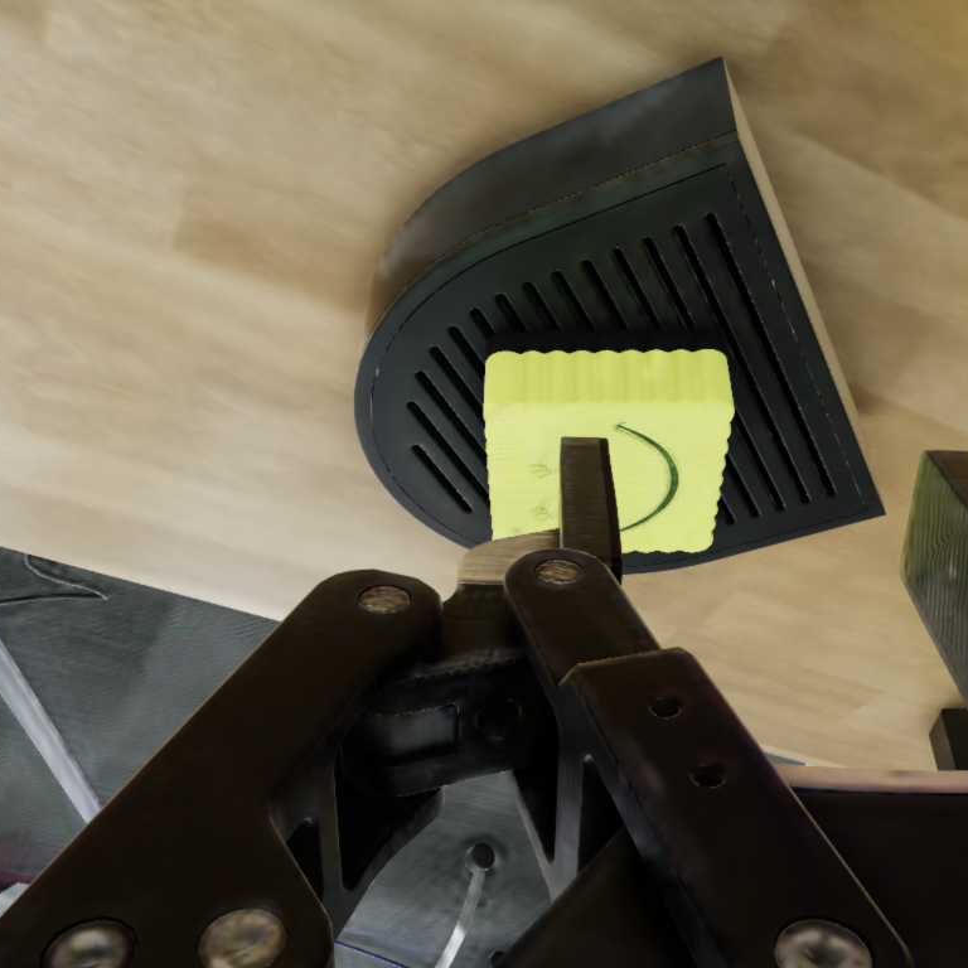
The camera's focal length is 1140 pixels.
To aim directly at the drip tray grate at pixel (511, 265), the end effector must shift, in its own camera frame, up.
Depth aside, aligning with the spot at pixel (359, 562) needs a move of 91 mm left and 102 mm down.
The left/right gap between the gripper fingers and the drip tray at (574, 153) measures 27 mm left.
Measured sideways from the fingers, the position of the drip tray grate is 39 mm left.
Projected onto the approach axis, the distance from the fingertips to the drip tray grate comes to 70 mm.
